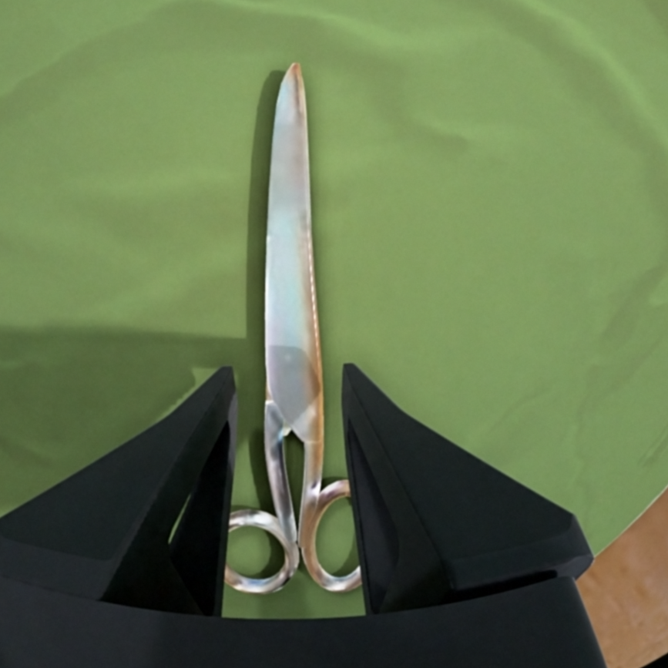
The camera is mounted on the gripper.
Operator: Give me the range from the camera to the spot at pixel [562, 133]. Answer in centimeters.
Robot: The camera is 13 cm from the spot at pixel [562, 133].
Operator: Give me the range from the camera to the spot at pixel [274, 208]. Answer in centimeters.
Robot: The camera is 12 cm from the spot at pixel [274, 208].
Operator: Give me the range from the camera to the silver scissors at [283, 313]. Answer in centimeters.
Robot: The camera is 12 cm from the silver scissors at [283, 313].
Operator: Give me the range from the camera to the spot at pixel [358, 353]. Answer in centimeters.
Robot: The camera is 13 cm from the spot at pixel [358, 353].
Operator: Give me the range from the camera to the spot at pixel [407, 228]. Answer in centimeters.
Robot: The camera is 13 cm from the spot at pixel [407, 228].
